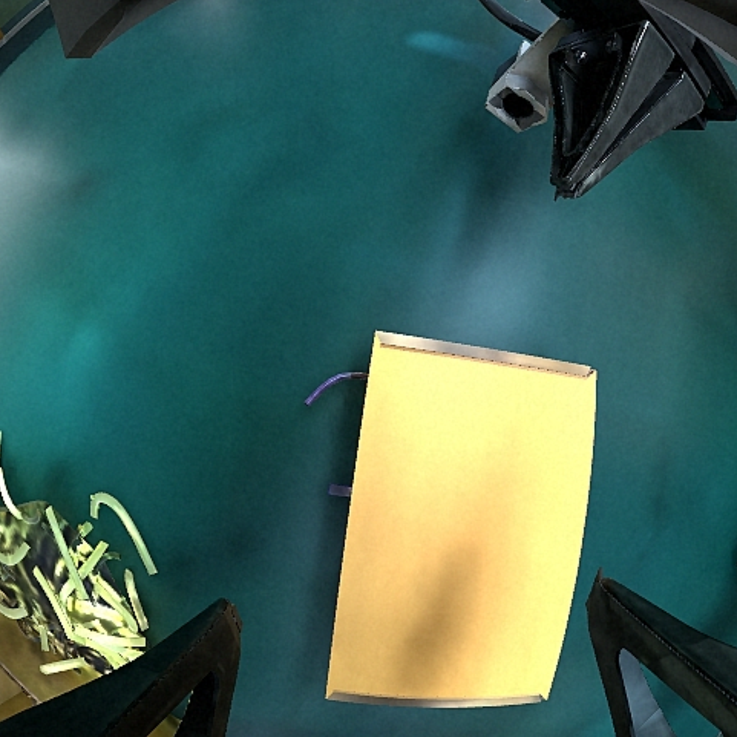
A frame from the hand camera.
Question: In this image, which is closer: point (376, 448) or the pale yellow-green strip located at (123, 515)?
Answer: point (376, 448)

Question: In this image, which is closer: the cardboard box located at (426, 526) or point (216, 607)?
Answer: point (216, 607)

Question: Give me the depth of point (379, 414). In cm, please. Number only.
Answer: 17.4

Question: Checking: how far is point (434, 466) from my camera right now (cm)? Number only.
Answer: 16.9

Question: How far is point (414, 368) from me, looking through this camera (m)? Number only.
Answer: 0.178

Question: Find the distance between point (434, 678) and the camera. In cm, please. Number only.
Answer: 14.7

